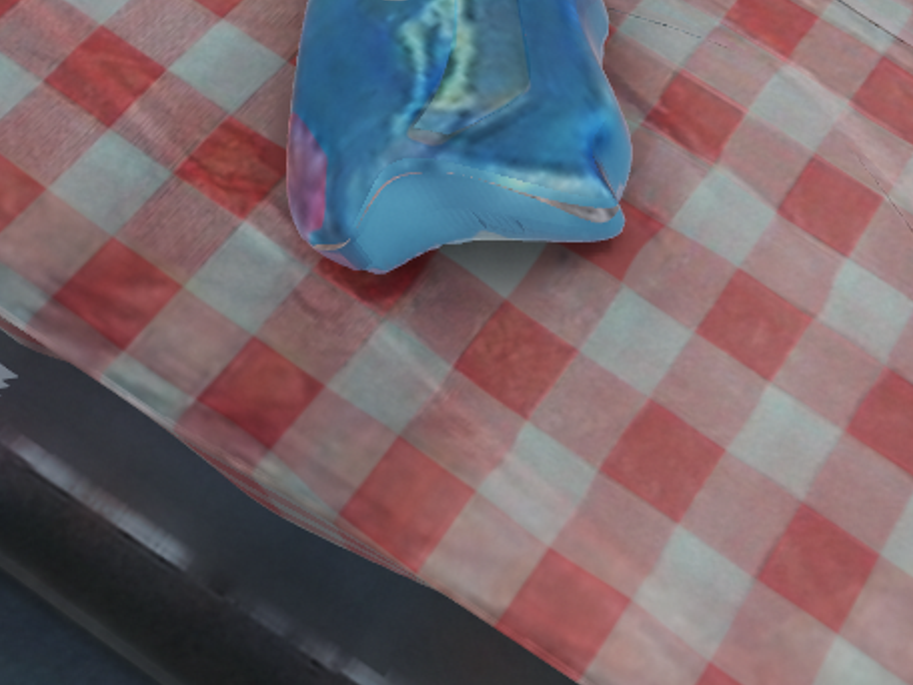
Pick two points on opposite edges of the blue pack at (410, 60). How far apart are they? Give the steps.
Real size ≈ 12.0 cm
Endpoints: (294, 78), (608, 30)
Apparent size = √((608 - 294)² + (78 - 30)²) = 318 px
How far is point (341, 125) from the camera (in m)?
0.366
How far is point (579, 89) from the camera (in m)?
0.376
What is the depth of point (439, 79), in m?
0.364
